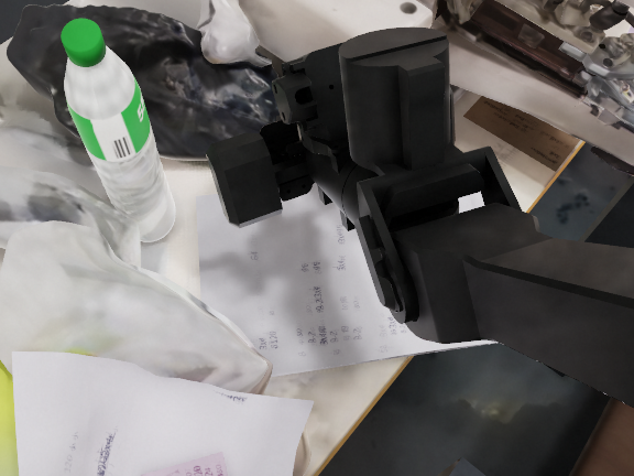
pixel 579,330 distance from lens (cm)	18.7
camera depth of pixel 48,463 (cm)	35.1
the clear water bottle near 122,127 to the white plastic bag near 35,305 straight line (cm)	13.5
